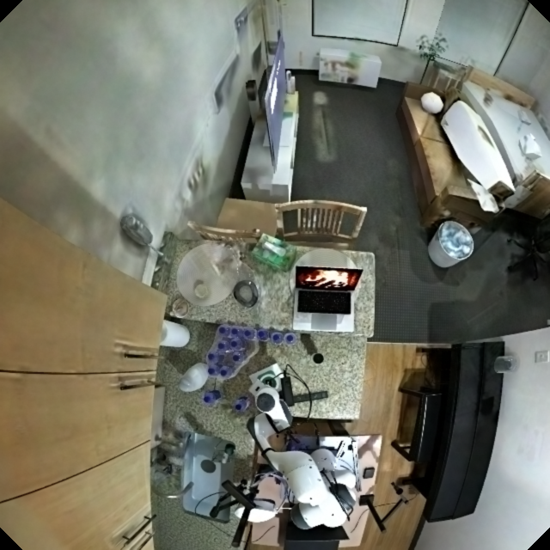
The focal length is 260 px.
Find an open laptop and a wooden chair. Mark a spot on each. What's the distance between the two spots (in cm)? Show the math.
Open laptop: pixel (328, 285), depth ≈ 128.2 cm
Wooden chair: pixel (309, 203), depth ≈ 136.4 cm
Gap across the image ≈ 45.5 cm
Depth gap = 136.4 − 128.2 = 8.2 cm
Distance = √(gap across the image² + depth gap²) = √(45.5² + 8.2²) = 46.2 cm
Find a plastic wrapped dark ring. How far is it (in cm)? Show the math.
Location: (237, 285)
Edges: (225, 285), (251, 269)
Size in pixels = √((251 − 225)² + (285 − 269)²) = 31 px
Actual size ≈ 16.4 cm
Distance = focal length × actual size / size in pixels = 260 × 16.4 / 31 = 137.5 cm
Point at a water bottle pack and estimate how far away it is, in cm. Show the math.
Location: (229, 361)
Edges: (208, 349), (254, 355)
Size in pixels = √((254 − 208)² + (355 − 349)²) = 46 px
Actual size ≈ 23.3 cm
Distance = focal length × actual size / size in pixels = 260 × 23.3 / 46 = 131.7 cm
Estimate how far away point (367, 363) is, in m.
2.09
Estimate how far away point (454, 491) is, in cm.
102.9
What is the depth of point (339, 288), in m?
1.29
